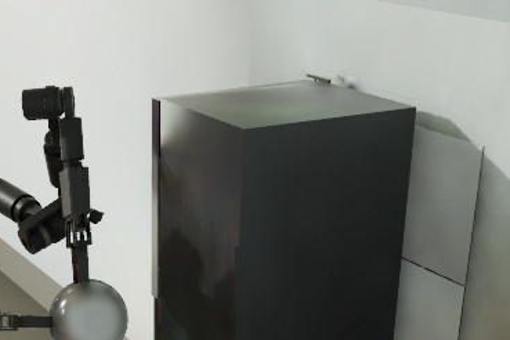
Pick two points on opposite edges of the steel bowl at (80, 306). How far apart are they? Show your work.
Actual size ≈ 15.4 cm
Edge pixels: (52, 323), (128, 316)
Size in the image = sqrt((128 - 52)^2 + (323 - 316)^2) = 76 px
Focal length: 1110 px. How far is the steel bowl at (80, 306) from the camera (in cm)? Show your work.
Depth = focal length * actual size / size in the image = 1110 * 15.4 / 76 = 224.9 cm
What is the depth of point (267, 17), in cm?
301.6
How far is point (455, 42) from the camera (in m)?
2.40
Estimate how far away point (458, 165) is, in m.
2.45
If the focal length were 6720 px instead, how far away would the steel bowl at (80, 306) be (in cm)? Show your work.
Depth = focal length * actual size / size in the image = 6720 * 15.4 / 76 = 1361.7 cm
